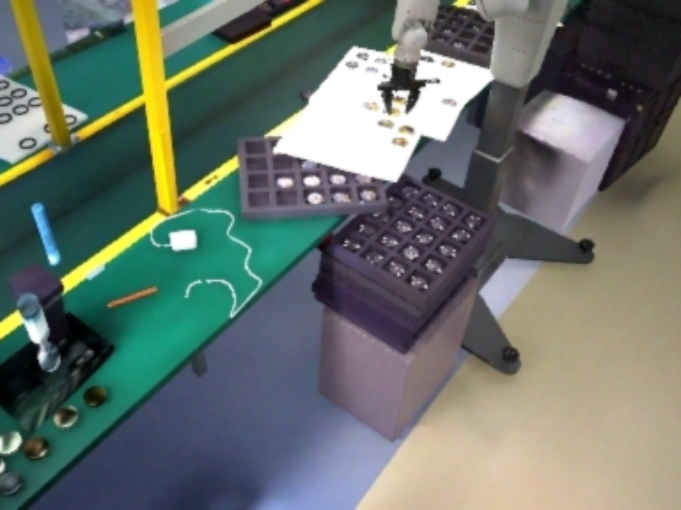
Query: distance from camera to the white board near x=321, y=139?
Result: The distance from the camera to the white board near x=321, y=139 is 2.05 m.
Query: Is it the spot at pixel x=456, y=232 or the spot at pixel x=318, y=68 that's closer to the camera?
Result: Between the spot at pixel x=456, y=232 and the spot at pixel x=318, y=68, the one more in the foreground is the spot at pixel x=456, y=232.
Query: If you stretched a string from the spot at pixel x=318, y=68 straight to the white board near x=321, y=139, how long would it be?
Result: The real-world distance between the spot at pixel x=318, y=68 and the white board near x=321, y=139 is approximately 0.53 m.
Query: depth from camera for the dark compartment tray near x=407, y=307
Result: The z-distance from the camera to the dark compartment tray near x=407, y=307 is 1.87 m.
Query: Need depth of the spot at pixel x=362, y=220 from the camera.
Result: From the lens, the spot at pixel x=362, y=220 is about 2.03 m away.
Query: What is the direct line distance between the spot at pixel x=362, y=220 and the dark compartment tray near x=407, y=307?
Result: The actual distance between the spot at pixel x=362, y=220 and the dark compartment tray near x=407, y=307 is close to 0.32 m.
